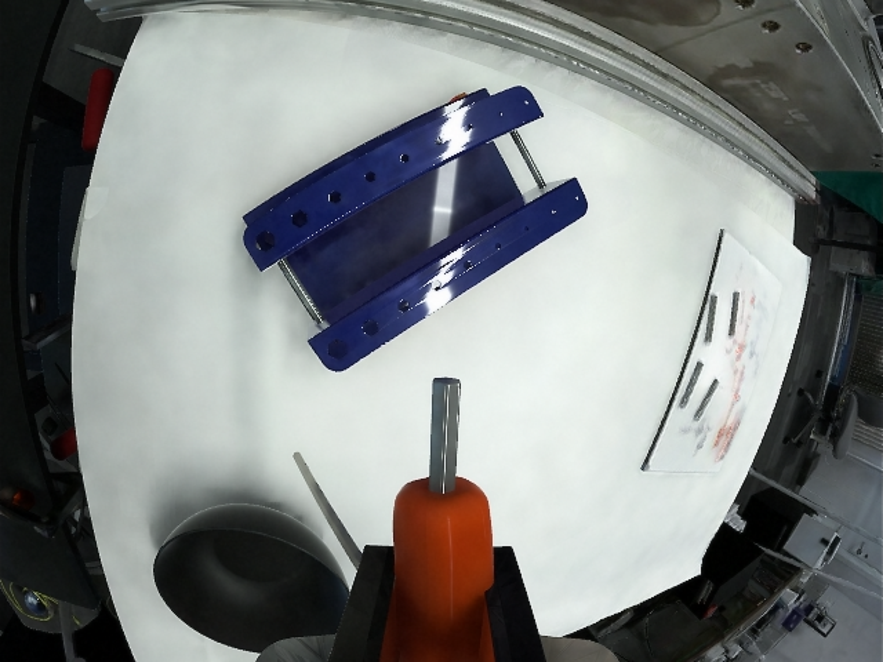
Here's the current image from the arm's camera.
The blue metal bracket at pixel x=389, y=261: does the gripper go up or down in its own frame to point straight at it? up
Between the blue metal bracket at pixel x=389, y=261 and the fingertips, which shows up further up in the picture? the blue metal bracket at pixel x=389, y=261
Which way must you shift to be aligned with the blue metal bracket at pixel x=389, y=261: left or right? left
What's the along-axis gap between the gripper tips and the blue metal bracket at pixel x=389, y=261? 22.3cm
